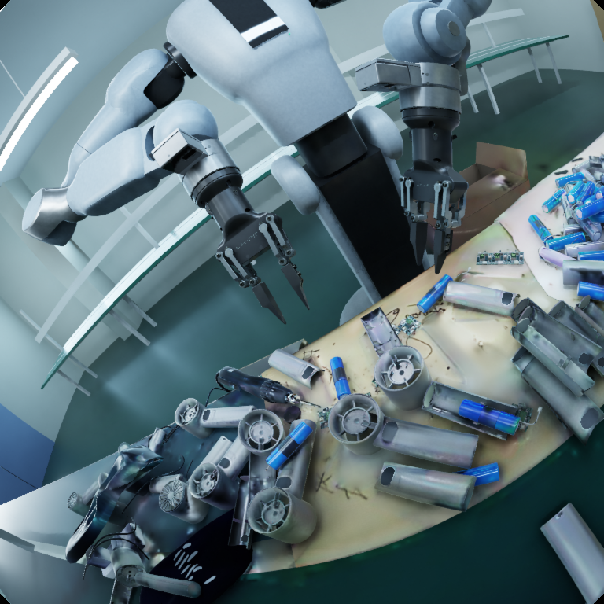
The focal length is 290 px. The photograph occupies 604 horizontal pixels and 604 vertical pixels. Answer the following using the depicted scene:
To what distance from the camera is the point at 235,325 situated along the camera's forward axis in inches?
83.66

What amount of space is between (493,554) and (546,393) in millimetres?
155

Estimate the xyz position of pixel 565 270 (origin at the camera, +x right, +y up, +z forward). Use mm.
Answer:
(312, 38, 240)

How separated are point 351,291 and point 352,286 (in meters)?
0.039

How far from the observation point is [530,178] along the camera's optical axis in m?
1.342

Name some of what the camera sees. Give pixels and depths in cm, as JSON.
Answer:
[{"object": "black electric screwdriver", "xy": [227, 377], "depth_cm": 48.3}, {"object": "green circuit board strip", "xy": [487, 259], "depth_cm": 36.3}, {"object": "blue battery", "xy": [421, 303], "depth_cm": 36.7}, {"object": "grey handle cover", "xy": [438, 486], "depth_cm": 19.7}, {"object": "grey fan", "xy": [355, 424], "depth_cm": 27.6}]

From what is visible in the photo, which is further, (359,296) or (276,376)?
(359,296)

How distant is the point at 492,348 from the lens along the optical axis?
0.923 ft

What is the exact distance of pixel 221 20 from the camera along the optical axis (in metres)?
0.301

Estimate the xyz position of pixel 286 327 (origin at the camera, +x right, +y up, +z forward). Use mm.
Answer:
(-93, -155, 1752)

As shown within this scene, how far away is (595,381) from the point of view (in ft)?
0.574

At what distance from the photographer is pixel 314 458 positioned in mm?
318

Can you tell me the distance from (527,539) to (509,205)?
132.8cm

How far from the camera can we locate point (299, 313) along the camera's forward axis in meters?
1.779

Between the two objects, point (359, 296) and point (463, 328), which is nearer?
point (463, 328)

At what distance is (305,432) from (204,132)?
391 mm

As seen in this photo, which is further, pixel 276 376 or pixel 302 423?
pixel 276 376

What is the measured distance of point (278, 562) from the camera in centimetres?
23.5
